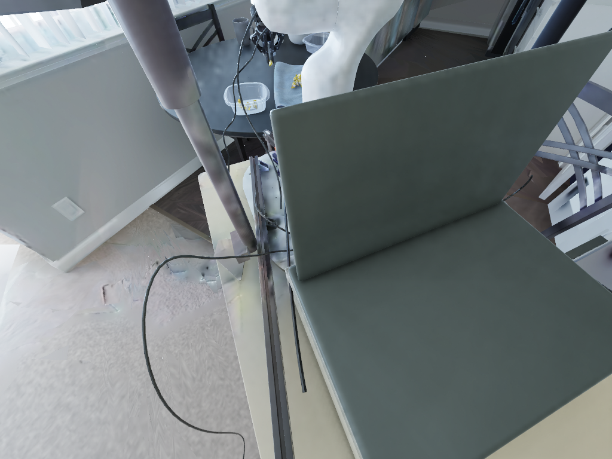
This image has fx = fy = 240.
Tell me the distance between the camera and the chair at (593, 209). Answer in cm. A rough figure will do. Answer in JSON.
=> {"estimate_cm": 75}
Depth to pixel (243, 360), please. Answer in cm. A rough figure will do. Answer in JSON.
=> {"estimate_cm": 42}
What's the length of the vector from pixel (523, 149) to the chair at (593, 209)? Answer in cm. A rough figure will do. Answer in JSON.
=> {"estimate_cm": 71}
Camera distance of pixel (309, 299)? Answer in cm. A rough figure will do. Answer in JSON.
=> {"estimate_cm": 35}
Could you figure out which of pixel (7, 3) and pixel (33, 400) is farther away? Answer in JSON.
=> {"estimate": "pixel (33, 400)"}
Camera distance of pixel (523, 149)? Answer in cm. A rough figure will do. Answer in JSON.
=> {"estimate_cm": 35}
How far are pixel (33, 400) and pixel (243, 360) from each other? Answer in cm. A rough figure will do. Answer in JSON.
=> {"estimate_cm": 134}
